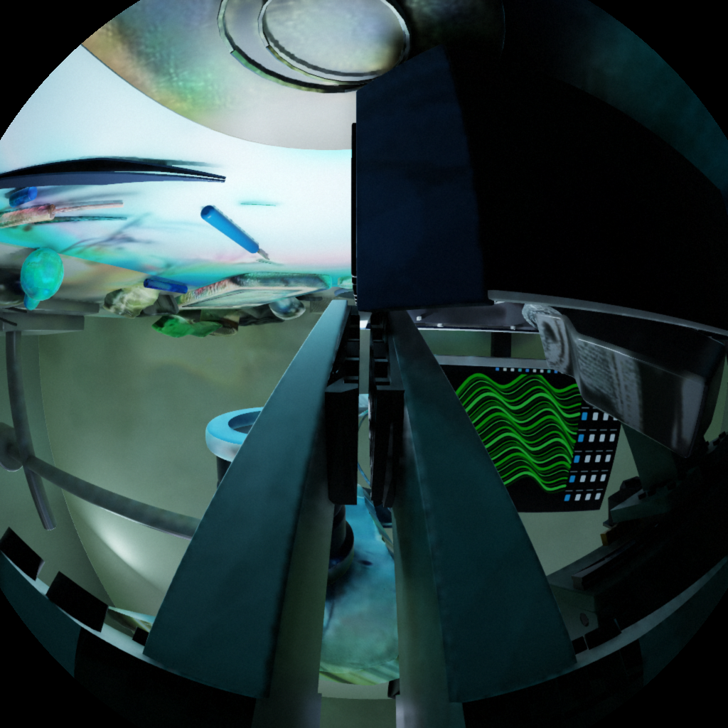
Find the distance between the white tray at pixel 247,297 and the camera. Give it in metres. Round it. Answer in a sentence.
The depth of the white tray at pixel 247,297 is 0.34 m.
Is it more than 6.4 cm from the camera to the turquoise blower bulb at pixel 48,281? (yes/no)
yes
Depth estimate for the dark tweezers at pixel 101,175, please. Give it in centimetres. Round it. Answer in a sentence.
The camera sees the dark tweezers at pixel 101,175 at a depth of 6 cm.
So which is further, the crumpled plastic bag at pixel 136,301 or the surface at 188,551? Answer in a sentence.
Comparing the crumpled plastic bag at pixel 136,301 with the surface at 188,551, the object at greater depth is the crumpled plastic bag at pixel 136,301.
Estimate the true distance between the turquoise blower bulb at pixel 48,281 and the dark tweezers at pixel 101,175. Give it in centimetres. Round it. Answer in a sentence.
The direct distance between the turquoise blower bulb at pixel 48,281 and the dark tweezers at pixel 101,175 works out to 13 cm.
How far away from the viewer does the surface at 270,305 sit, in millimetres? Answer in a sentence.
The depth of the surface at 270,305 is 412 mm.
